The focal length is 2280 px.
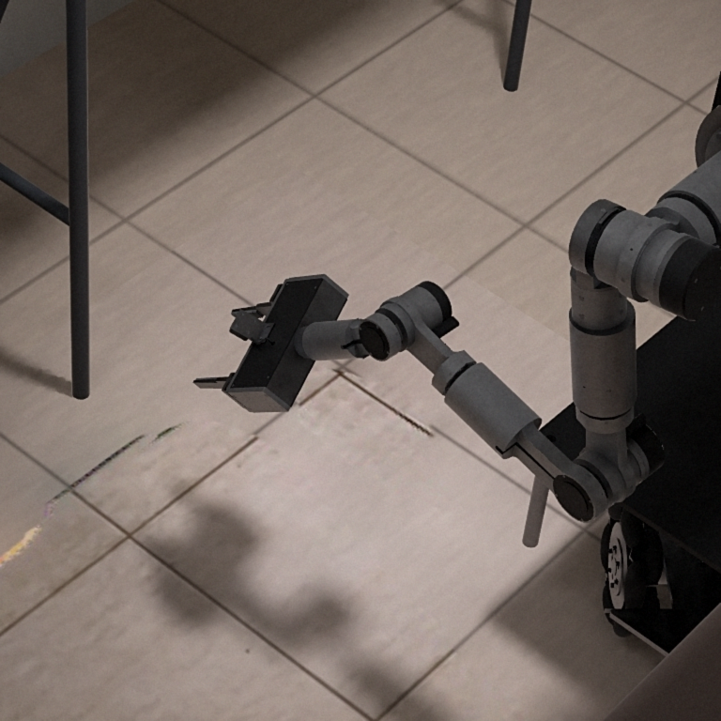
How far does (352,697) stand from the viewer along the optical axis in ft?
9.083

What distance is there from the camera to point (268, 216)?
337.1 centimetres

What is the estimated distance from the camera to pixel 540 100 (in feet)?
11.882

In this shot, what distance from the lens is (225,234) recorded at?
3.336 meters

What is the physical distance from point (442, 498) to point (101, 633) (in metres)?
0.498

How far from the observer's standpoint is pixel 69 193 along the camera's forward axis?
9.272 ft

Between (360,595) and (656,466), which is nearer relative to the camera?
(656,466)

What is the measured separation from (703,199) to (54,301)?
1273mm

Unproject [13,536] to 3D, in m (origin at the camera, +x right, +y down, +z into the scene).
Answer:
(-0.441, 0.224, 2.900)

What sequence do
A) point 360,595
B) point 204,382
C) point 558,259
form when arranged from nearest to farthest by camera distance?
point 204,382 < point 360,595 < point 558,259

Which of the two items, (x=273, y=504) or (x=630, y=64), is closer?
(x=273, y=504)

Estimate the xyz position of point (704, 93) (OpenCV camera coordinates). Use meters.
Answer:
(0.554, -0.430, 3.673)

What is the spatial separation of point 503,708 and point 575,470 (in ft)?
1.651

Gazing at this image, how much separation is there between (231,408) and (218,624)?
370mm

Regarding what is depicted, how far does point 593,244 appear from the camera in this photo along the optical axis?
7.146 ft

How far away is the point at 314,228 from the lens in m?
3.361

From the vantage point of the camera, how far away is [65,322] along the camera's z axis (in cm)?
317.8

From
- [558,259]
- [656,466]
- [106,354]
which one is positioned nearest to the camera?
[656,466]

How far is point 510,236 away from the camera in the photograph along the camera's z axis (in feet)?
11.115

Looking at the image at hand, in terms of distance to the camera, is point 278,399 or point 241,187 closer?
point 278,399

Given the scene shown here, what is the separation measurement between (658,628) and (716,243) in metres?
0.667

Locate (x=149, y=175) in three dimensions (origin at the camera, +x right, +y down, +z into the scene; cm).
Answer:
(-31.6, -27.8, 341.3)

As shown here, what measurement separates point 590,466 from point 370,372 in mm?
809
